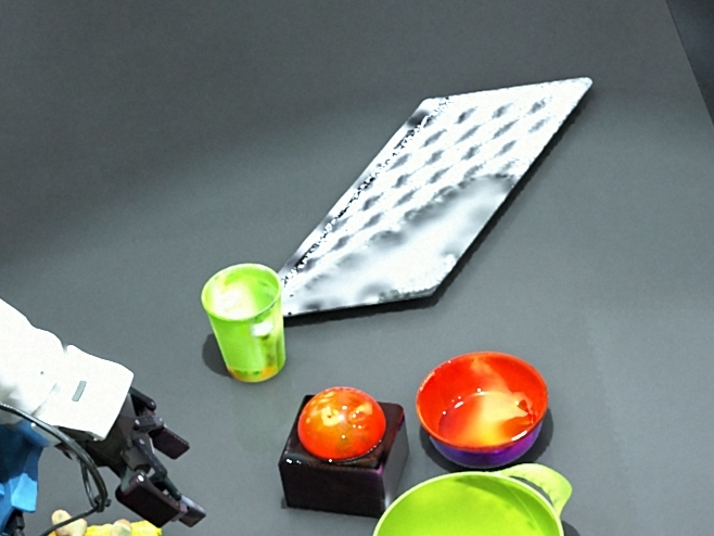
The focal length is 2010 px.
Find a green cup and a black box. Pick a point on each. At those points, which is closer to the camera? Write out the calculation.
Green cup: pixel (245, 290), depth: about 227.6 cm
Black box: pixel (329, 466), depth: about 205.8 cm
Comparison: 205.8 < 227.6
Closer to the camera: black box
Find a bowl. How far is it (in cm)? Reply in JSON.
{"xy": [480, 461], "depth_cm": 211.6}
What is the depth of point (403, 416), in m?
2.12
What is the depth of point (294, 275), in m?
2.36
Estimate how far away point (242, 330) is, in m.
2.21
